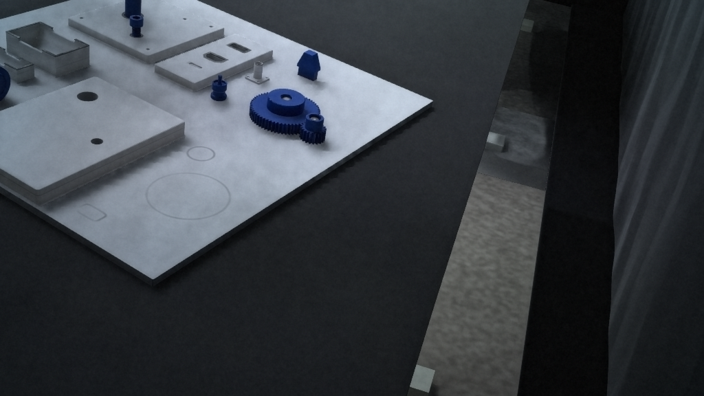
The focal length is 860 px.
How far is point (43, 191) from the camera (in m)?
0.60
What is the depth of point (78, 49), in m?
0.77
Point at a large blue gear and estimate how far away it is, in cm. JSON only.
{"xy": [277, 111], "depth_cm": 74.5}
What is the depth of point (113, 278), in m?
0.56
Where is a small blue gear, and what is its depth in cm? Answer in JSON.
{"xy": [311, 132], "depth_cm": 72.9}
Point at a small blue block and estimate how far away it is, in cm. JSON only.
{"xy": [311, 71], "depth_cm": 83.2}
